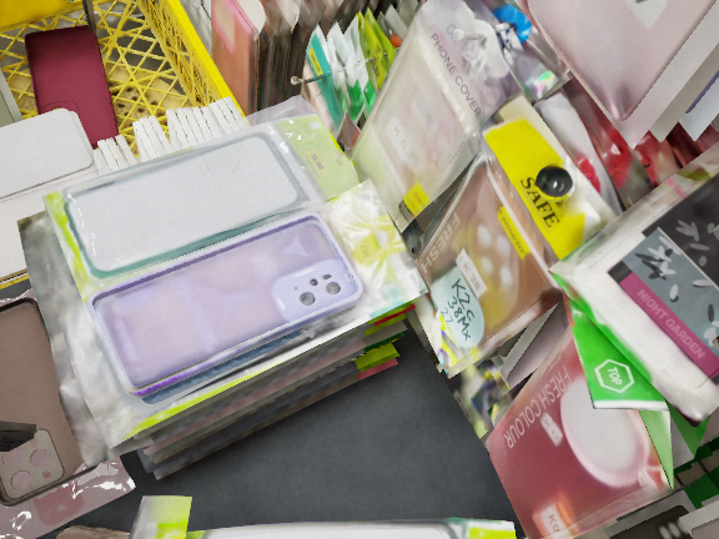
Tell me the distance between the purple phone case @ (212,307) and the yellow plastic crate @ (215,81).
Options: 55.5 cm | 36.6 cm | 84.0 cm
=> 36.6 cm
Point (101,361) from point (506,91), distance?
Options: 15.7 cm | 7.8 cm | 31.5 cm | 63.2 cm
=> 31.5 cm
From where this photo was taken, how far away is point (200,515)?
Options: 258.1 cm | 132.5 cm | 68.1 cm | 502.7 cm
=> 68.1 cm
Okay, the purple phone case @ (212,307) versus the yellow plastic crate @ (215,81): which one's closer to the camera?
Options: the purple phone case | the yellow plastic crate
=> the purple phone case
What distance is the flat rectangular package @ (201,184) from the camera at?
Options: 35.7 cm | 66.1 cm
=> 66.1 cm
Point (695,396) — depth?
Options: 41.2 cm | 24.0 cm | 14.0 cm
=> 41.2 cm
